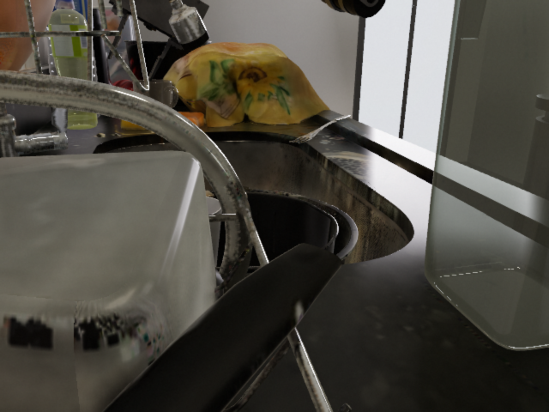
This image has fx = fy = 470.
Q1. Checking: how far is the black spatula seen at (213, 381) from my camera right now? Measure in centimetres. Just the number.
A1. 10.7

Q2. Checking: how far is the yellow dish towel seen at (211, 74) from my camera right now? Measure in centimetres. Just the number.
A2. 94.8

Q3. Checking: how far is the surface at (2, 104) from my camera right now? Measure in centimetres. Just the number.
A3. 51.0

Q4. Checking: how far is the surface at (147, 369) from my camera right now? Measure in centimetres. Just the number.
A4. 11.0

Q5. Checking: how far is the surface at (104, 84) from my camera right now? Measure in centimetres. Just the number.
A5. 20.0

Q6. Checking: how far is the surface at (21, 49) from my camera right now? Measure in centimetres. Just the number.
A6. 22.9

